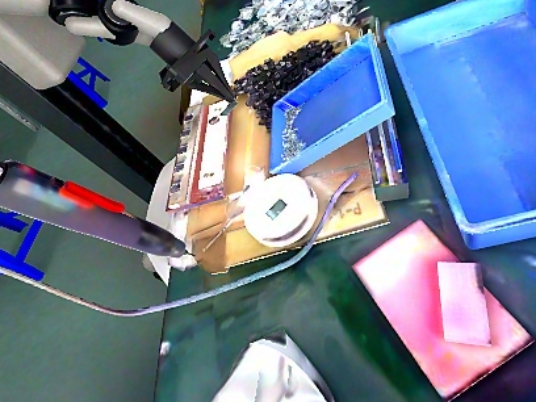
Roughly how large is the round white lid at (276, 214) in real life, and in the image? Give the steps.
Physical size ~ 10.8 cm
Edge pixels: (254, 236), (308, 183)
Apparent size = sqrt((308 - 254)**2 + (236 - 183)**2) = 76 px
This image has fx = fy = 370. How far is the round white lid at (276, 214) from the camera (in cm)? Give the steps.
Depth = focal length * physical size / apparent size = 370 * 10.8 / 76 = 52.6 cm
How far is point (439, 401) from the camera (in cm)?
35.8
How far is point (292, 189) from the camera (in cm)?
53.9
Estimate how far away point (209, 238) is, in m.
0.578
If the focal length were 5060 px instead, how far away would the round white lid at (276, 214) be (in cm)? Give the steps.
Depth = focal length * physical size / apparent size = 5060 * 10.8 / 76 = 719.1 cm
